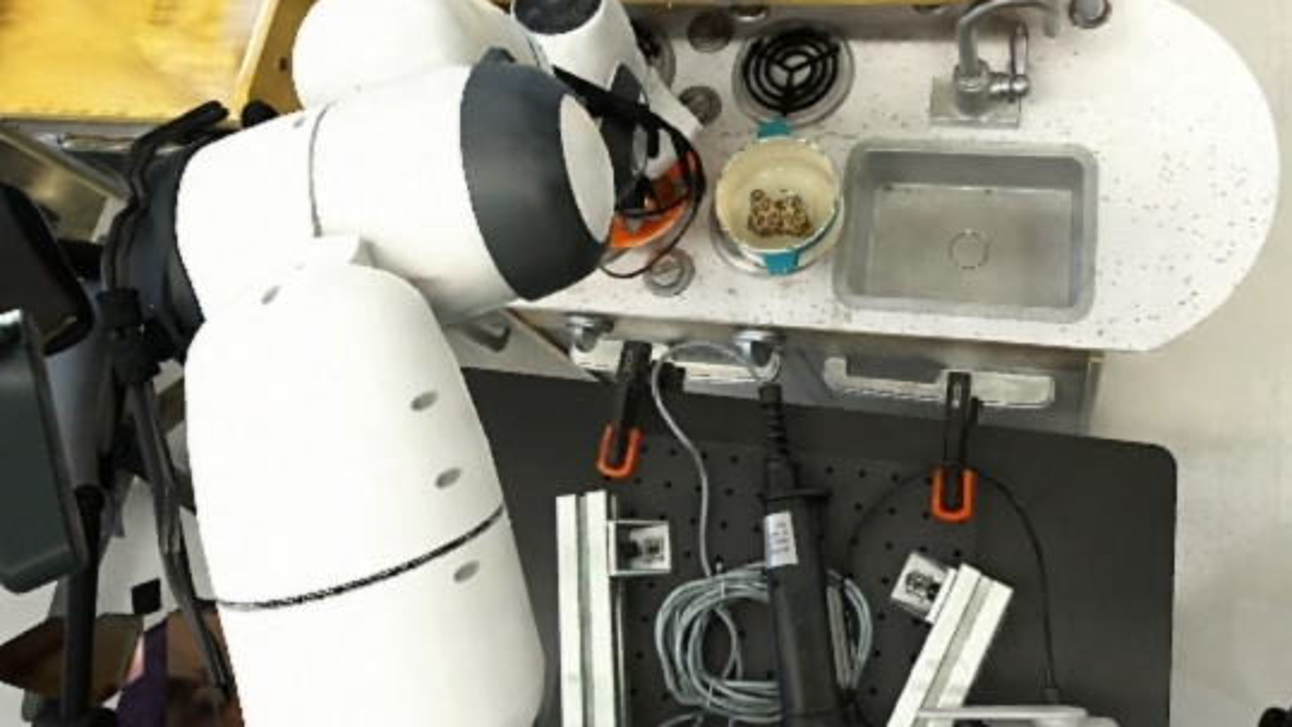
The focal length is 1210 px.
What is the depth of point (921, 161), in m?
1.259
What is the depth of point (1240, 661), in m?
1.506
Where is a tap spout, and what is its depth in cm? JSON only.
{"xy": [967, 63], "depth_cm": 115.6}
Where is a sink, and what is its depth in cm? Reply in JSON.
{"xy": [904, 229], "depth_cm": 128.7}
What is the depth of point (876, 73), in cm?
129.3
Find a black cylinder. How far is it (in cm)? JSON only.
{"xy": [818, 675], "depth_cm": 83.1}
